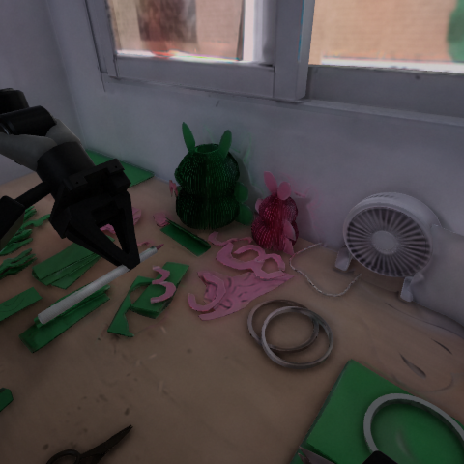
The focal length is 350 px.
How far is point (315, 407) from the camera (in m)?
0.355
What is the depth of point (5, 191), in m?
0.846
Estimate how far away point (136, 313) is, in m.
0.481
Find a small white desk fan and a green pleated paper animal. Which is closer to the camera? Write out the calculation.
Small white desk fan: at (376, 244), depth ≈ 46.0 cm
Green pleated paper animal: at (215, 198), depth ≈ 60.9 cm
Compare the depths: 46.0 < 60.9
Closer: small white desk fan
